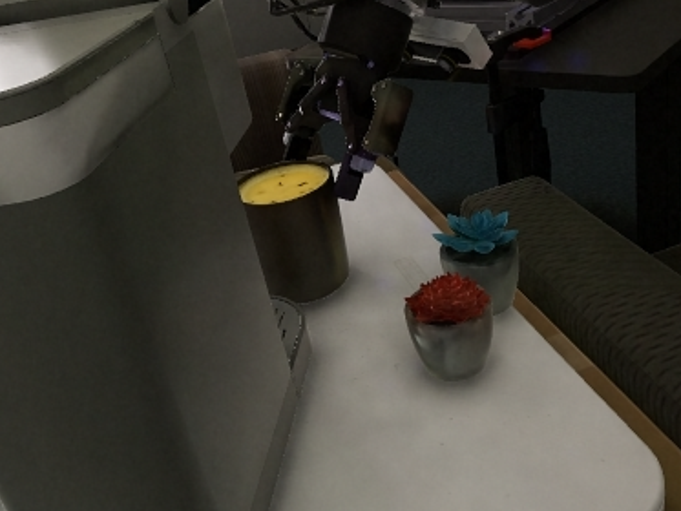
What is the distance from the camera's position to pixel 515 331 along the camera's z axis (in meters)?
0.575

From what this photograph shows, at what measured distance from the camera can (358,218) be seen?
788 millimetres

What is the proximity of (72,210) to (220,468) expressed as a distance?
169 millimetres

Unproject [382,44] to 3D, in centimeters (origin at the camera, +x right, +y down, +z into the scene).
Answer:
(3.5, -17.4, 61.9)

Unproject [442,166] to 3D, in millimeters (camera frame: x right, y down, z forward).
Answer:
(343, -295, 2505)

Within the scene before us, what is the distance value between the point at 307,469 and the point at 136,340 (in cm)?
20.3

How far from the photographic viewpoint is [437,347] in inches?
20.34

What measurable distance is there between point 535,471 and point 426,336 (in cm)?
11.2

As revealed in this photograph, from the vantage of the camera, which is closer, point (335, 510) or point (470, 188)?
point (335, 510)

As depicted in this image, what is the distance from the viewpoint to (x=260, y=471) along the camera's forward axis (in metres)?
0.458

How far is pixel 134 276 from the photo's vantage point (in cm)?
33.1

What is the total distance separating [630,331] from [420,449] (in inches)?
9.59

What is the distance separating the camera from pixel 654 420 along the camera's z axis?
1.936 ft

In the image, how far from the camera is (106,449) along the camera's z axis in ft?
1.151

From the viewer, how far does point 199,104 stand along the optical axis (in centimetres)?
41.9

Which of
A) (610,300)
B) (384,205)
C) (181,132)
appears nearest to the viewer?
(181,132)
